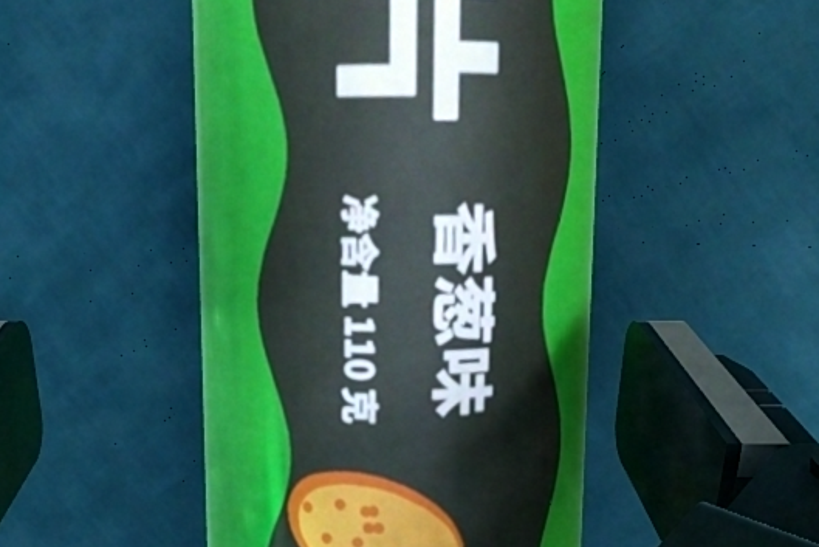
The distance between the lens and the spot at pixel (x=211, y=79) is 140 millimeters.
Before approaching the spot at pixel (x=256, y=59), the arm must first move 10 millimeters to the left and 44 millimeters up.
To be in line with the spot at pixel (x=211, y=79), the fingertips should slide 18 millimeters to the left.
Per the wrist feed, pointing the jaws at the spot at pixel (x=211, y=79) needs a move up.
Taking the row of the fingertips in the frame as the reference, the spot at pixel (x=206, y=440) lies below it.
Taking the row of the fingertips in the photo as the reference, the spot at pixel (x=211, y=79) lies above it.
